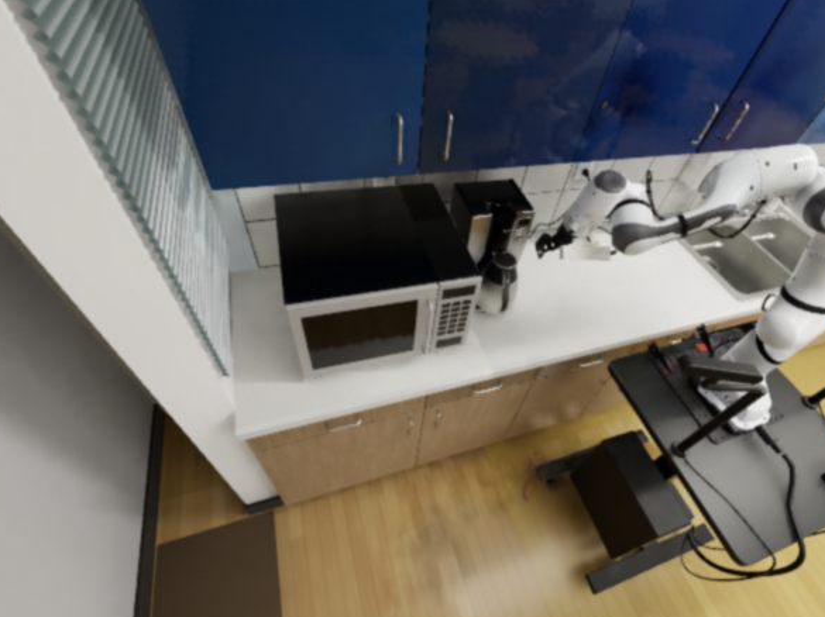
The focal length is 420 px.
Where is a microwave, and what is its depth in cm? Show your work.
Location: (381, 258)
Endpoints: (282, 288), (469, 250)
Span in the image = √((469 − 282)² + (288 − 250)²) = 191 px
Actual span ≈ 50.6 cm
Distance from the camera = focal length × actual span ÷ span in the image = 420 × 50.6 ÷ 191 = 111.3 cm
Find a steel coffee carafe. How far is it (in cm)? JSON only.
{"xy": [498, 292], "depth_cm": 141.2}
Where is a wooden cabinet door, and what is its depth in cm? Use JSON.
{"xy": [491, 410], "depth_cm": 166.0}
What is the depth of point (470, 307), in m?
1.21
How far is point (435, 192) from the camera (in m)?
1.37
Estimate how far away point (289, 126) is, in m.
0.81
